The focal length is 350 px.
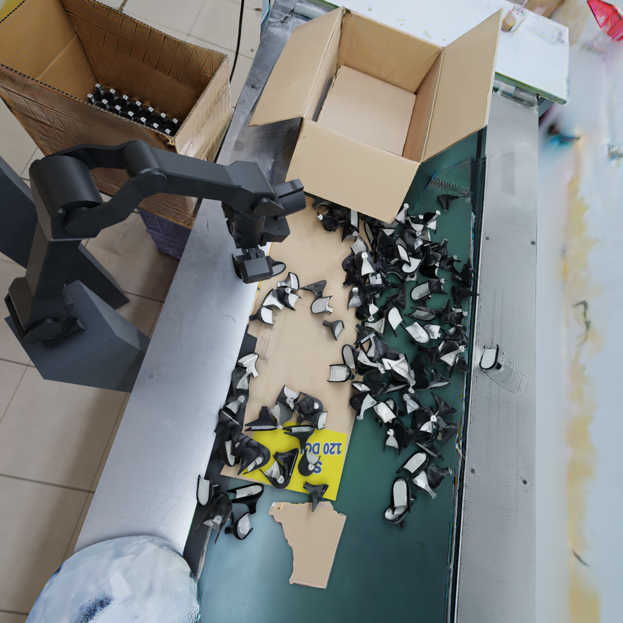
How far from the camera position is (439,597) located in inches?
30.01

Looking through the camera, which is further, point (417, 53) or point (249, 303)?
point (417, 53)

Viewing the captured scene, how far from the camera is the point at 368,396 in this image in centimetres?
79.3

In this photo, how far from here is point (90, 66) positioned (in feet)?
3.282

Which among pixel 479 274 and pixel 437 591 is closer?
pixel 437 591

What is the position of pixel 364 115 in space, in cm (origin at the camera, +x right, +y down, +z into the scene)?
(15.7, -58.0, 102.5)

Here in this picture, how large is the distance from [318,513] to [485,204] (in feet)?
3.228

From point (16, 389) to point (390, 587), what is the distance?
4.978 feet

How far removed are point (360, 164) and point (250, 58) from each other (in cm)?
182.4

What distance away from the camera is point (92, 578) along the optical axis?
23.37 inches

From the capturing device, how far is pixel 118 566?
0.608 m

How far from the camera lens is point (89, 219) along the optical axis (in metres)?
0.374

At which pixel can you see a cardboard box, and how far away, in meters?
[346,155], 0.795 meters

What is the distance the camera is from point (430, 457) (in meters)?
0.842

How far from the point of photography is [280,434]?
2.555ft

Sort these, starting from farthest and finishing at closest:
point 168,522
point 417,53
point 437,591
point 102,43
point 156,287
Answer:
point 156,287 > point 417,53 > point 102,43 > point 437,591 > point 168,522

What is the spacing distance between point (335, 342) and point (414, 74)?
0.855m

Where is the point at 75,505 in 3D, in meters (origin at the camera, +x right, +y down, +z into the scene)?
(-0.900, 0.743, 1.319)
